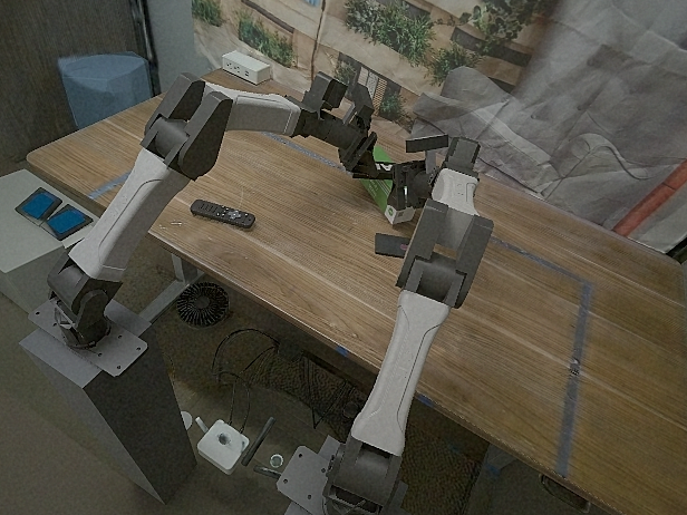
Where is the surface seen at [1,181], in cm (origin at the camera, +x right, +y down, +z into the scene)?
(-135.9, -30.3, 162.8)

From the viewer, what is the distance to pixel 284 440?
1.451 meters

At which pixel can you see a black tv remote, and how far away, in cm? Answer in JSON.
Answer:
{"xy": [200, 205], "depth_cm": 89.8}

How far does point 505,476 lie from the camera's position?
1.414 m

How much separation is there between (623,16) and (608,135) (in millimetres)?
253

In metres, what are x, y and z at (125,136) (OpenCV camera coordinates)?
(-0.554, -0.308, 1.044)

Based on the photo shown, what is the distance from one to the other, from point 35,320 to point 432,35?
3.460 feet

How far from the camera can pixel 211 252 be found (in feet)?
2.771

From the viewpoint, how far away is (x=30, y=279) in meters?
1.455

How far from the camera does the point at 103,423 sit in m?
0.765

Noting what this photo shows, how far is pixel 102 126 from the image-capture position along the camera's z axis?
3.461 feet

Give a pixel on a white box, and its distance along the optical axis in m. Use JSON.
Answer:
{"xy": [258, 68], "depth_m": 1.306}

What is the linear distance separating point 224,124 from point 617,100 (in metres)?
0.882

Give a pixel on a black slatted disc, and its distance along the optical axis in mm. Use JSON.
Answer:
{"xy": [204, 305], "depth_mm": 1657}

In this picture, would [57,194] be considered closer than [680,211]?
No

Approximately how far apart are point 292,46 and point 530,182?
2.646 ft

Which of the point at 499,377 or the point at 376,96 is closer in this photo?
the point at 499,377

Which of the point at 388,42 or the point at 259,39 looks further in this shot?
the point at 259,39

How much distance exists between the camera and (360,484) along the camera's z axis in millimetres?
489

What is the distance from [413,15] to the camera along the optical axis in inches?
40.86
